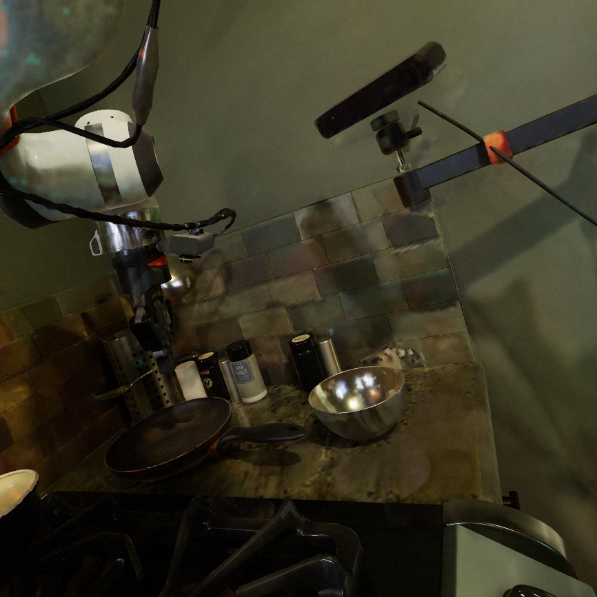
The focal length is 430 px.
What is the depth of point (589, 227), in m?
0.542
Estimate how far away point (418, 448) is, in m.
0.478
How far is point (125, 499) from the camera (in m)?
0.569
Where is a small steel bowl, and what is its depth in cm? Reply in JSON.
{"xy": [343, 405], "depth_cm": 58.9}
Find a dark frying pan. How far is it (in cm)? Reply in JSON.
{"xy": [151, 451], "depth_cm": 67.9}
